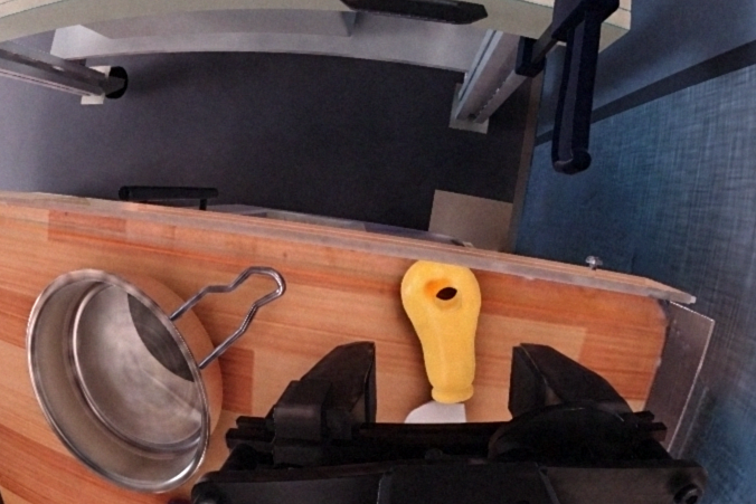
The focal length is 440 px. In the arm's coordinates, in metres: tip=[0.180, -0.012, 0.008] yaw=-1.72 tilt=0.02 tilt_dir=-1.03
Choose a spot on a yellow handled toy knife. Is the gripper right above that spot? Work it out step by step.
Yellow handled toy knife: at (447, 346)
Where the gripper would land: (440, 351)
Error right in the picture ≈ 0.003 m
Error up in the picture ≈ 0.001 m
Picture right, in the arm's axes = (cos(yaw), sin(yaw)) = (cos(-1.72), sin(-1.72)) = (-0.149, -0.989)
Picture up, in the arm's axes = (-sin(yaw), cos(yaw)) = (0.989, -0.149)
Move = error right * picture right + error up * picture up = 0.003 * (-0.149, -0.989) + 0.001 * (0.989, -0.149) = (0.001, -0.003) m
New position = tip + move = (0.180, -0.012) + (0.001, -0.003) = (0.181, -0.015) m
Distance to move = sqrt(0.001^2 + (-0.003)^2) = 0.003 m
Lined up (within 0.02 m)? 0.003 < 0.02, so yes
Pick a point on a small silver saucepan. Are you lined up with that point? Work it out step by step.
Small silver saucepan: at (144, 395)
Where the gripper would land: (440, 351)
Error right in the picture ≈ -0.133 m
Error up in the picture ≈ -0.031 m
Picture right, in the arm's axes = (cos(yaw), sin(yaw)) = (cos(-1.72), sin(-1.72)) = (-0.149, -0.989)
Picture up, in the arm's axes = (-sin(yaw), cos(yaw)) = (0.989, -0.149)
Move = error right * picture right + error up * picture up = -0.133 * (-0.149, -0.989) + (-0.031) * (0.989, -0.149) = (-0.011, 0.136) m
New position = tip + move = (0.180, -0.012) + (-0.011, 0.136) = (0.169, 0.124) m
Distance to move = sqrt((-0.011)^2 + 0.136^2) = 0.136 m
Lined up (within 0.02 m)? 0.136 >= 0.02, so no
